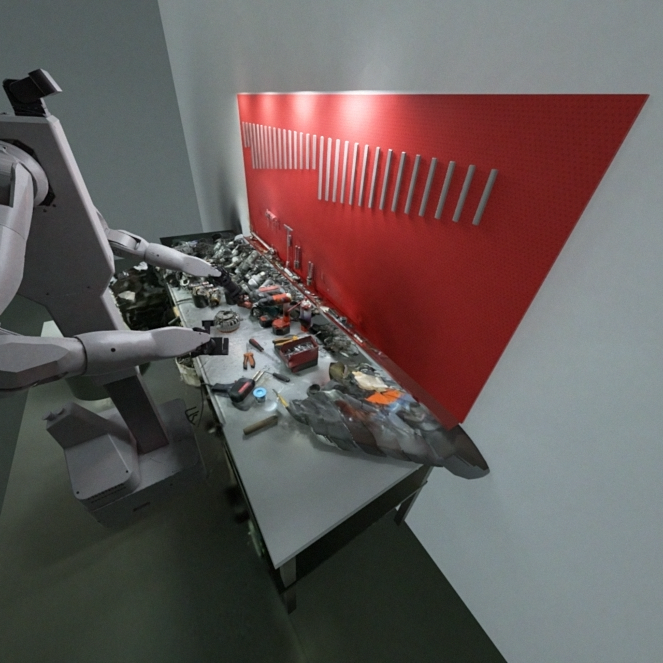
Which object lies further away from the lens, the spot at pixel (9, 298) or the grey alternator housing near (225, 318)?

The grey alternator housing near (225, 318).

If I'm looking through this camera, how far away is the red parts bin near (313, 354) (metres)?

1.300 metres.

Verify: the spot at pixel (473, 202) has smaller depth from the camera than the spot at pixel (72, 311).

Yep.

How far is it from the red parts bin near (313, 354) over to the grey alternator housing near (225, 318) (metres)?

0.518 metres.

